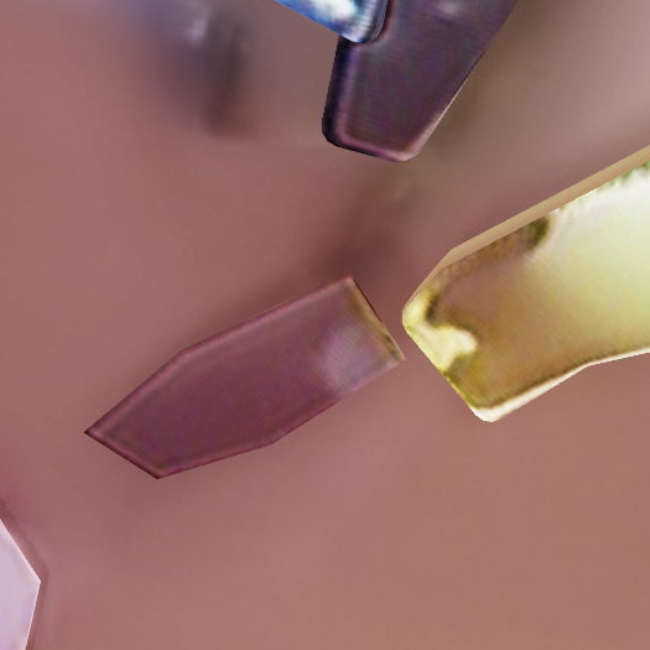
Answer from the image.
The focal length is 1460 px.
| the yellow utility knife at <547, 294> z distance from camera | 268 millimeters |
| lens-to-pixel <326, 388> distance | 290 millimeters |
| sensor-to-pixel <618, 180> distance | 261 millimeters |
